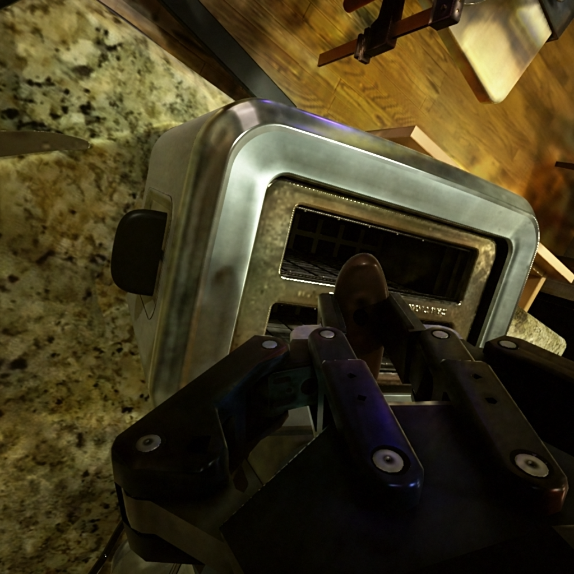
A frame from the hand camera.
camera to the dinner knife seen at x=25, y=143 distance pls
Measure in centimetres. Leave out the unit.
29.9
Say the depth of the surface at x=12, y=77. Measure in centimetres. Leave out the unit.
28.8
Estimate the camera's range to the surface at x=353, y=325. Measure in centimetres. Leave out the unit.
16.0
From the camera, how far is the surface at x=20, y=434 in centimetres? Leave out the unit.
35.8
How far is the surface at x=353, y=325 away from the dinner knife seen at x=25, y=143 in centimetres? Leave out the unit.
29.2
